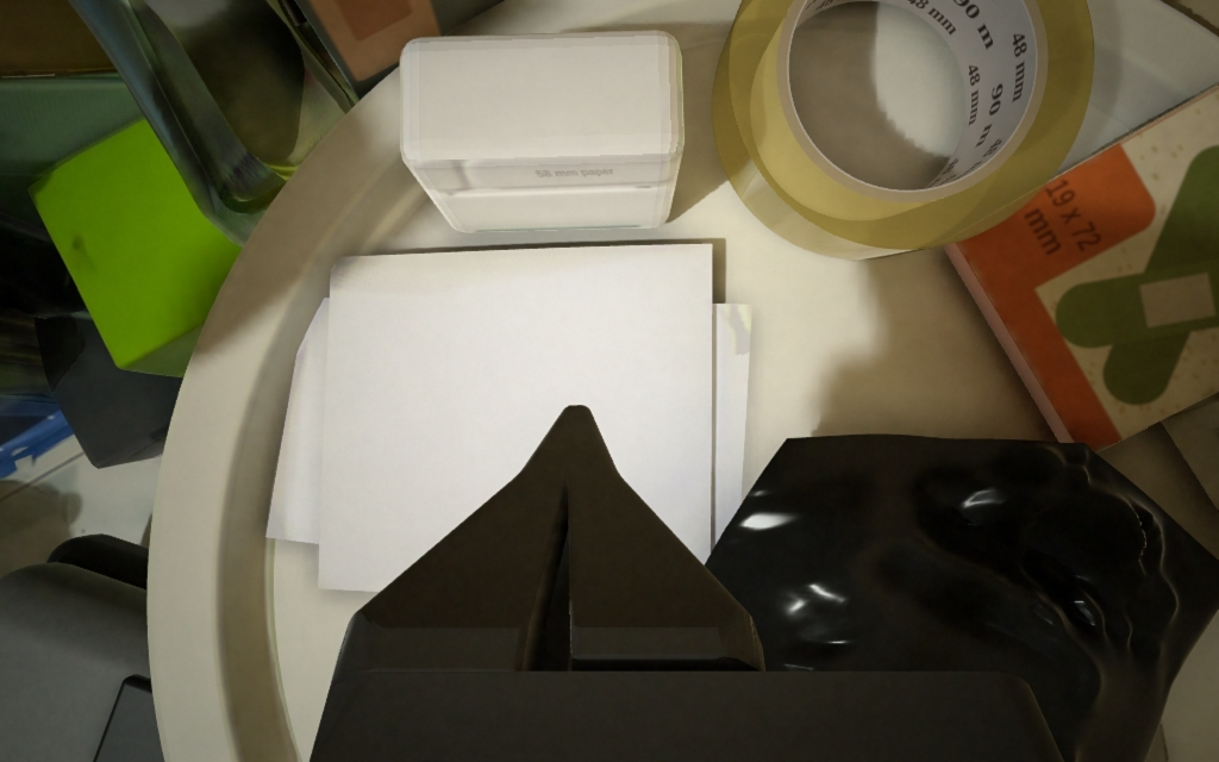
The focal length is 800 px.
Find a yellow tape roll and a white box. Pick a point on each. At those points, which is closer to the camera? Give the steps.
Yellow tape roll: pixel (1018, 82), depth ~ 24.8 cm
White box: pixel (620, 151), depth ~ 21.9 cm
Comparison: 21.9 < 24.8
Answer: white box
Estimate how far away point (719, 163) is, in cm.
29.4
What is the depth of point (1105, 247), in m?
0.265
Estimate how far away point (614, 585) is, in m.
0.091
